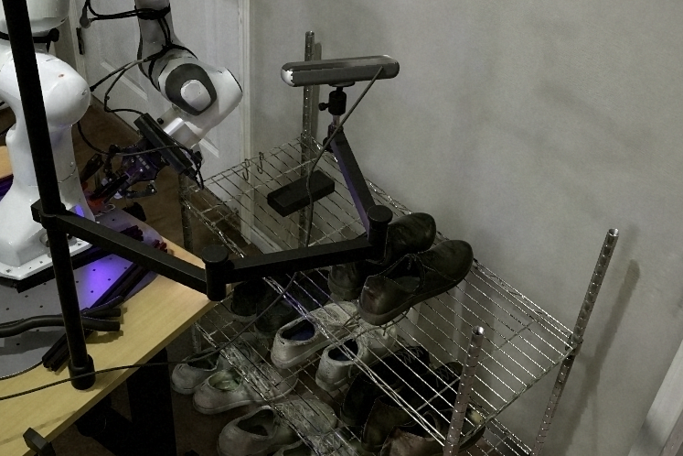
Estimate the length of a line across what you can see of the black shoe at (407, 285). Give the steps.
Real size ≈ 9.8 cm
Opposite edges: (394, 263), (417, 303)
Size in pixels = √((417 - 394)² + (303 - 263)²) = 46 px
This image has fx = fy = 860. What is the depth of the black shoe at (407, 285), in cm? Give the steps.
Distance = focal length × real size / size in pixels = 860 × 9.8 / 46 = 183.2 cm
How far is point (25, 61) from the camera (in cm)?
103.2
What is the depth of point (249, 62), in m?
2.36
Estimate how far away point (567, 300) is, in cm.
185.7
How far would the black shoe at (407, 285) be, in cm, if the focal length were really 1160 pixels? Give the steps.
Distance = focal length × real size / size in pixels = 1160 × 9.8 / 46 = 247.1 cm
